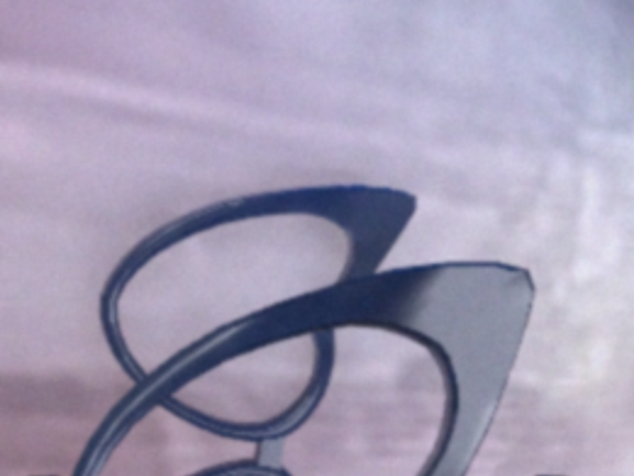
Query: Judge whether the spot at (x=110, y=443) lies more than 7 centimetres away from the camera.
Result: Yes.
Query: Judge whether the spot at (x=318, y=313) lies more than 20 centimetres away from the camera.
Result: No.
Query: Judge whether the spot at (x=181, y=372) lies more than 6 centimetres away from the camera.
Result: Yes.
Query: Judge whether the spot at (x=218, y=347) lies more than 5 centimetres away from the camera.
Result: Yes.
